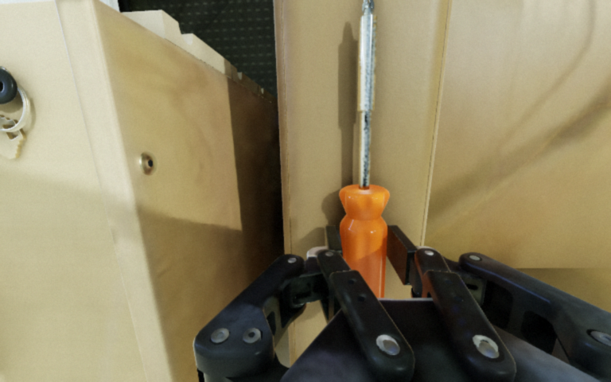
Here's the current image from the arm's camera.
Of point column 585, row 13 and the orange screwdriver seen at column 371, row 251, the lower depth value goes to the orange screwdriver seen at column 371, row 251.
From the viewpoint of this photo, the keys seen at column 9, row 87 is 12 cm away.
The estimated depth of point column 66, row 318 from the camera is 16 cm.
